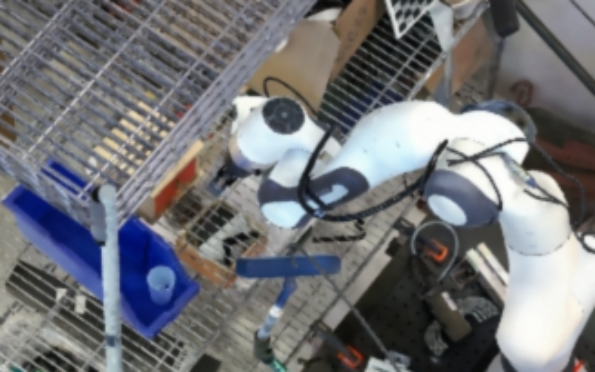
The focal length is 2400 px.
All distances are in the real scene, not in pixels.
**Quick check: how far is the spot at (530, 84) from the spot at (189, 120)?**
Best guess: 1.91 m.

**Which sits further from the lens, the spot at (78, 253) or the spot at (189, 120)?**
The spot at (78, 253) is the farther one.

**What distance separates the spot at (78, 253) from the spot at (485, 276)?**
0.74 m

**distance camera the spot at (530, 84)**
Estimated at 5.31 m.

